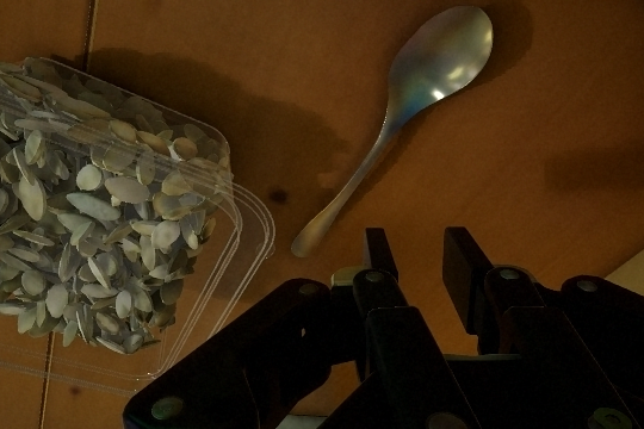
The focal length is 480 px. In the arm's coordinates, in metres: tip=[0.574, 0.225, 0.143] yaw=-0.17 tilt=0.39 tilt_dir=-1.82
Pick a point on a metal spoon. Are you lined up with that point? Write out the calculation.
Metal spoon: pixel (465, 48)
Where the gripper would land: (396, 134)
Error right in the image: about 0.022 m
Error up in the image: about 0.047 m
Image right, in the arm's axes = (cos(yaw), sin(yaw)) = (cos(-0.17), sin(-0.17)) = (0.986, -0.169)
Image up, in the arm's axes = (-sin(yaw), cos(yaw)) = (0.169, 0.986)
Move = error right * image right + error up * image up = 0.022 * (0.986, -0.169) + 0.047 * (0.169, 0.986) = (0.030, 0.043) m
Target = tip + move = (0.574, 0.225) + (0.030, 0.043) = (0.604, 0.268) m
Distance to move = sqrt(0.030^2 + 0.043^2) = 0.052 m
Lined up (within 0.02 m)? 0.052 >= 0.02, so no
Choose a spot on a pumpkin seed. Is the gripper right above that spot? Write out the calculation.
Pumpkin seed: pixel (93, 201)
Where the gripper would land: (396, 134)
Error right in the image: about -0.129 m
Error up in the image: about -0.005 m
Image right, in the arm's axes = (cos(yaw), sin(yaw)) = (cos(-0.17), sin(-0.17)) = (0.986, -0.169)
Image up, in the arm's axes = (-sin(yaw), cos(yaw)) = (0.169, 0.986)
Move = error right * image right + error up * image up = -0.129 * (0.986, -0.169) + (-0.005) * (0.169, 0.986) = (-0.128, 0.017) m
Target = tip + move = (0.574, 0.225) + (-0.128, 0.017) = (0.446, 0.242) m
Distance to move = sqrt((-0.128)^2 + 0.017^2) = 0.129 m
Lined up (within 0.02 m)? 0.129 >= 0.02, so no
